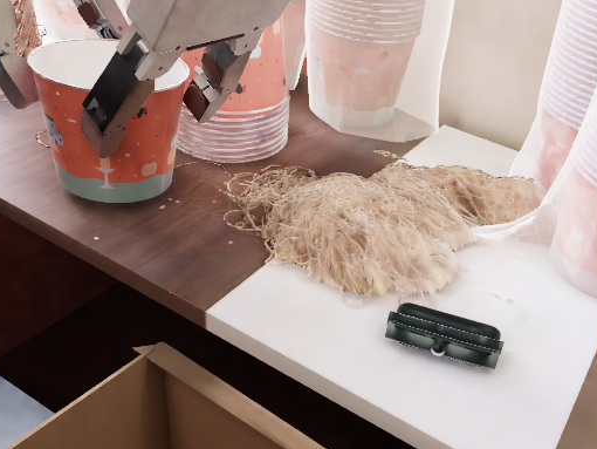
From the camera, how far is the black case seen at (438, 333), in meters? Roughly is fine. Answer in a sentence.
Relative to the camera, the black case seen at (438, 333) sits at a depth of 0.61 m.
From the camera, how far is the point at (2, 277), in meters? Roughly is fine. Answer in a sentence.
From the lens, the point at (2, 277) is about 1.32 m away.
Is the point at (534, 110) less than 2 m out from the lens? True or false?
True
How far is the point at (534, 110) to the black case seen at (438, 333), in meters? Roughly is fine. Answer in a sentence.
As the crow flies, the point at (534, 110) to the black case seen at (438, 333) is 0.49 m.
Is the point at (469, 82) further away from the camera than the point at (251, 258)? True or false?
True
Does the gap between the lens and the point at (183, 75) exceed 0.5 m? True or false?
True
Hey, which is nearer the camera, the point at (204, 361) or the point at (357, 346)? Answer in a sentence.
Of the point at (204, 361) and the point at (357, 346), the one in front from the camera's view is the point at (357, 346).
